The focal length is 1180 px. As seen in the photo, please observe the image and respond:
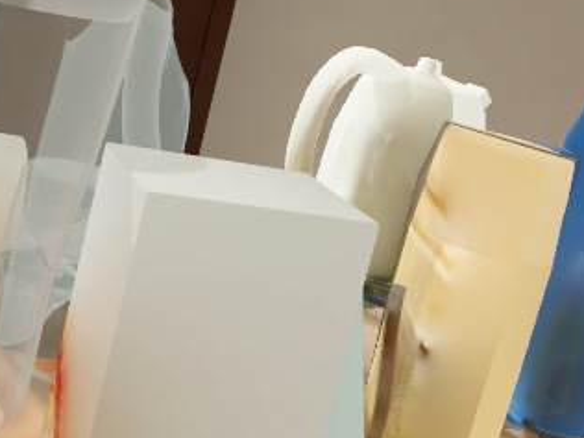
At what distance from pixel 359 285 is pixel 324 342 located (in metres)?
0.03

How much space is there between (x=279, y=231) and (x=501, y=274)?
0.19 metres

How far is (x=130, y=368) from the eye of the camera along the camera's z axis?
19.93 inches

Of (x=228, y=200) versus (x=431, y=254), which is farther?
(x=431, y=254)

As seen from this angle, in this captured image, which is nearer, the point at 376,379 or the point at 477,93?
the point at 376,379

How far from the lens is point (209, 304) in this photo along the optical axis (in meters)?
0.51

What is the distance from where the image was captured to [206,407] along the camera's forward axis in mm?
529

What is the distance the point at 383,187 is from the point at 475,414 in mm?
379

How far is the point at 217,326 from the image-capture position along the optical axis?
1.701 feet

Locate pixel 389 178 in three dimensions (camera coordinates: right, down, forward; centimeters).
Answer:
(8.4, -3.6, 103.2)

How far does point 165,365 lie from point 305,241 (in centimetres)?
8.2

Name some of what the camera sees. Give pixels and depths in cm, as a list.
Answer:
- pale yellow container (457, 342): 67.0 cm

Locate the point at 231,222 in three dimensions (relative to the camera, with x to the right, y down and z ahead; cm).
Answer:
(-2.6, 0.2, 50.5)

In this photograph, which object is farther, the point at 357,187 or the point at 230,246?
the point at 357,187

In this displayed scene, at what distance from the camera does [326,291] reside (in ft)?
1.76

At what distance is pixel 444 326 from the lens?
0.67 metres

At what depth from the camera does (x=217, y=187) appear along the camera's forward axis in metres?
0.52

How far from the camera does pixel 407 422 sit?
27.05 inches
